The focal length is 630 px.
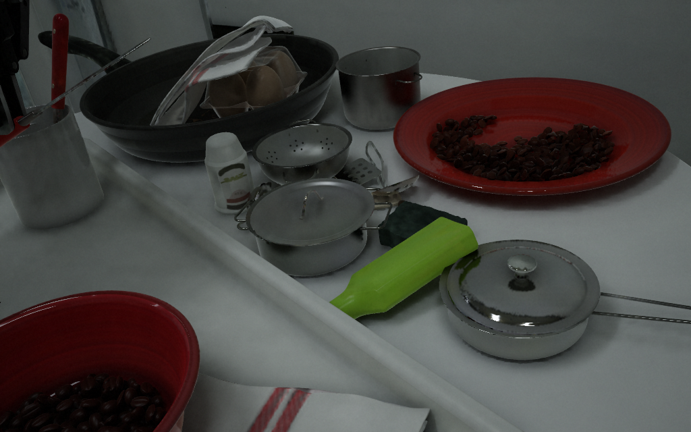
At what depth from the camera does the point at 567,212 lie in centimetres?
52.4

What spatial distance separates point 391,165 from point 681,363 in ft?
1.08

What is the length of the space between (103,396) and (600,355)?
0.30m

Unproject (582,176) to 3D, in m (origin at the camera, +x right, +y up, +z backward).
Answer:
(0.203, 0.034, -0.537)

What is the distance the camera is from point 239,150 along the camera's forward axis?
567 millimetres

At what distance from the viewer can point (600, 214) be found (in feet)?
1.69

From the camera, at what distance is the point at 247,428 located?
14.14 inches

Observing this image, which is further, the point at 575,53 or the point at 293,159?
the point at 575,53

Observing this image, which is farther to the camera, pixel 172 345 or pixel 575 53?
pixel 575 53

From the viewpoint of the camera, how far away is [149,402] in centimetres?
37.4

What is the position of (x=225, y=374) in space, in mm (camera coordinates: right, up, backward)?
(-77, -102, -406)

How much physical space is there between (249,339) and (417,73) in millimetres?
370

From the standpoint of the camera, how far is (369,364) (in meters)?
0.38

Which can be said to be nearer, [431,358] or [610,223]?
[431,358]

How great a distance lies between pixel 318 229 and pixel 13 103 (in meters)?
0.25

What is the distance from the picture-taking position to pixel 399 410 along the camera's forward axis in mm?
349

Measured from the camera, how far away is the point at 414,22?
941mm
